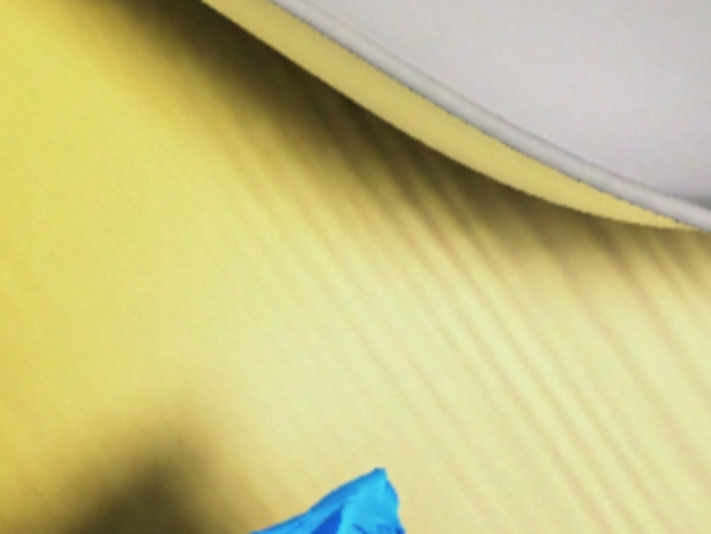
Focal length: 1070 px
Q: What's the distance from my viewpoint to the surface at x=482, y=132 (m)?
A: 0.105 meters, roughly.
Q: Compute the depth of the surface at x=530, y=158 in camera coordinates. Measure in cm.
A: I'd say 10.4 centimeters.
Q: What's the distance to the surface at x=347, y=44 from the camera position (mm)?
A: About 105 millimeters.
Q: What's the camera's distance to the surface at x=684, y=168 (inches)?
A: It's roughly 5.9 inches from the lens.
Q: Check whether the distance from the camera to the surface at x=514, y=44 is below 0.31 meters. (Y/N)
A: Y
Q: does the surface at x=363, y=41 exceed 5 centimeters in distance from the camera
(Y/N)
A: Y
